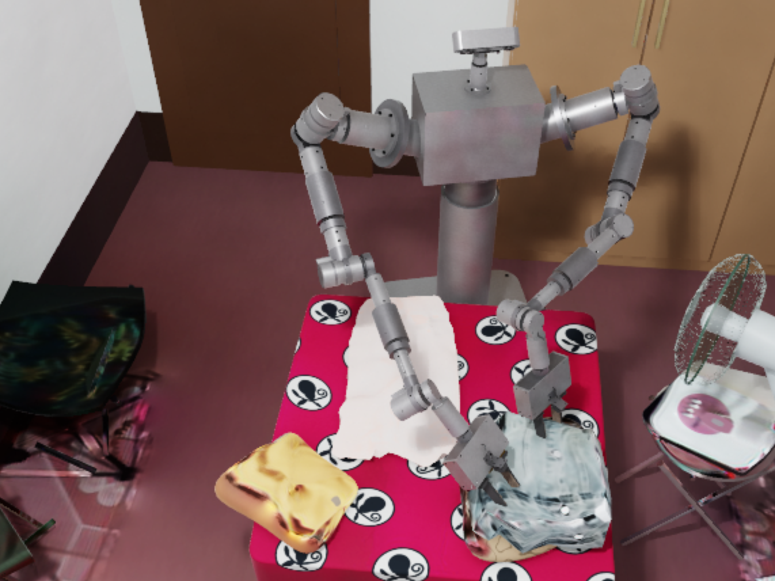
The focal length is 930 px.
### depth of the electric fan
I need it in meters. Return JSON.
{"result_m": 2.45}

### Measure the width of the folded yellow garment from the image. I need it in meters. Return JSON.
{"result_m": 0.27}

### From the round stool at x=699, y=471, how far is the folded yellow garment at x=281, y=481 (meters)? Return JSON.
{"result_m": 1.05}

### From the camera's point of view, which is nearer: the round stool at x=699, y=471 or the folded patterned clothing? Return JSON.
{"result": "folded patterned clothing"}

### For this image, determine the depth of the folded yellow garment. I need it in meters. Return JSON.
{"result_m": 2.14}

